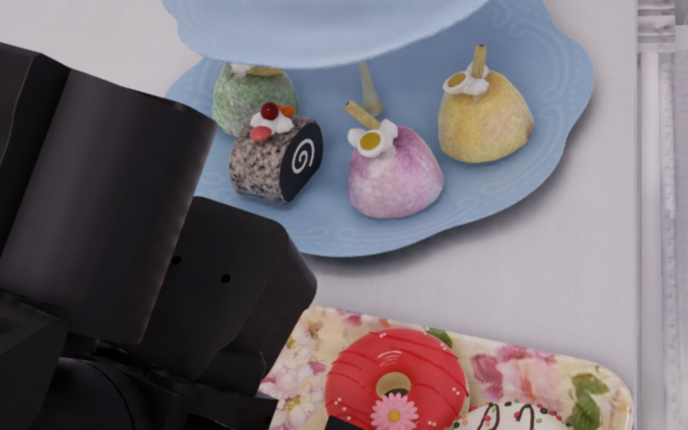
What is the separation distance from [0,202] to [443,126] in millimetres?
376

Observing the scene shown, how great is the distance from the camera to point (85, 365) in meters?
0.277

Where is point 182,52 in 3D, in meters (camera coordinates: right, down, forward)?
(-0.115, -0.115, 0.707)

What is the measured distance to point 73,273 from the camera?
23.1 centimetres

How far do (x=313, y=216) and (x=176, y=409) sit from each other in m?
0.291

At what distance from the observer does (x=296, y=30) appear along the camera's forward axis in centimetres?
53.2

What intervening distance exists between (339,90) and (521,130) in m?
0.134

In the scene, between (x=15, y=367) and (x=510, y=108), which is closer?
(x=15, y=367)

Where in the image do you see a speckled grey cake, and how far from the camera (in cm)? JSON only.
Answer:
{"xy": [270, 170], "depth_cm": 55.1}

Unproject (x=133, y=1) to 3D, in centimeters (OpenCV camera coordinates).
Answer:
(-16.1, -16.4, 76.4)

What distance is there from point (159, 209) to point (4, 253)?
0.123 ft

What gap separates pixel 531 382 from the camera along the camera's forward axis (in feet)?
1.529

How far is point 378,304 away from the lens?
0.523 m

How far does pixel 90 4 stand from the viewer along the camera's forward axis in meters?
0.771

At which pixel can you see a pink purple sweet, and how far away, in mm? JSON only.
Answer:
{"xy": [382, 181], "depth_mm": 540}

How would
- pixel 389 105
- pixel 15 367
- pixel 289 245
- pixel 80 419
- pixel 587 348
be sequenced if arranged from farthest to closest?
pixel 389 105 → pixel 587 348 → pixel 289 245 → pixel 80 419 → pixel 15 367

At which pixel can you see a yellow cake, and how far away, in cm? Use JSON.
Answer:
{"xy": [489, 111], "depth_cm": 55.4}

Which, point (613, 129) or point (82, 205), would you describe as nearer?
point (82, 205)

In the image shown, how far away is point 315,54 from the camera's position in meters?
0.510

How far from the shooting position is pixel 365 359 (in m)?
0.460
